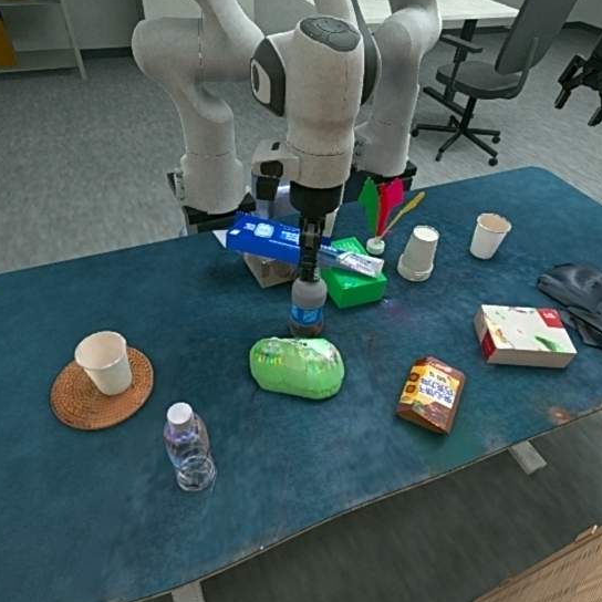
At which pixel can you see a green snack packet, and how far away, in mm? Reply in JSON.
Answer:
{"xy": [320, 357], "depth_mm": 728}

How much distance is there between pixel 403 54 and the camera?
3.083 ft

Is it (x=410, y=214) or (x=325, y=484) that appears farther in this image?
(x=410, y=214)

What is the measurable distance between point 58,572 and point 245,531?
0.23 metres

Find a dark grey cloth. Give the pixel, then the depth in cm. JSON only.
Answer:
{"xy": [591, 288], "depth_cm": 91.4}

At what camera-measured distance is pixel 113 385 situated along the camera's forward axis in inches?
26.84

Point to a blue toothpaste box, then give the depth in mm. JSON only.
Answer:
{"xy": [241, 237], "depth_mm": 836}

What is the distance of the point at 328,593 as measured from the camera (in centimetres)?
116.5

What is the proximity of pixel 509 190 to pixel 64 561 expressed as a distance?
1.29 meters

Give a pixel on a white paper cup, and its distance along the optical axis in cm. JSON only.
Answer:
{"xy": [112, 374], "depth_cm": 66.1}

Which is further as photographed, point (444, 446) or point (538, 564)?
point (538, 564)

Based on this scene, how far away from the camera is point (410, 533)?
1279mm

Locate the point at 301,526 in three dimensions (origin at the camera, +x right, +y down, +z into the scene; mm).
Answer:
(1, 303, 588)

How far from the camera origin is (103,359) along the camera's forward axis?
0.71m

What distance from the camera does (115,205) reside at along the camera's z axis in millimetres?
2318

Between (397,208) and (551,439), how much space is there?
1.03m

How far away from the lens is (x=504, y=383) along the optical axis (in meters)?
0.77

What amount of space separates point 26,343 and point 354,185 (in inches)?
36.57

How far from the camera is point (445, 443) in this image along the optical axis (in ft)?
2.24

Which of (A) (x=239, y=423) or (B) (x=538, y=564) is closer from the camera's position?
(A) (x=239, y=423)

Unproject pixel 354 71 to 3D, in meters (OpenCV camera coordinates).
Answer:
(0.060, -0.254, 0.474)
